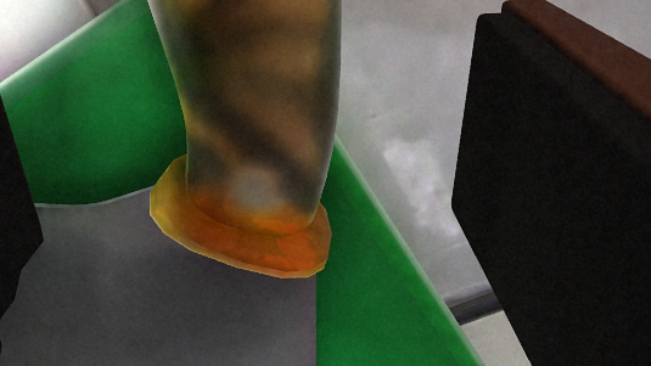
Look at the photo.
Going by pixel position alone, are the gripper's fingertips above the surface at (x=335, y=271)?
Yes
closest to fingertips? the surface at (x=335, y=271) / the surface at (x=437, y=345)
The surface at (x=335, y=271)
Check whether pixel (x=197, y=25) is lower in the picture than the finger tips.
No
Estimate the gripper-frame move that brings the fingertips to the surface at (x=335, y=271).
1.7 cm right / 4.2 cm down / 2.2 cm forward
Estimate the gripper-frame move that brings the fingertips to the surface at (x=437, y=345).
3.7 cm right / 6.0 cm down / 2.1 cm forward
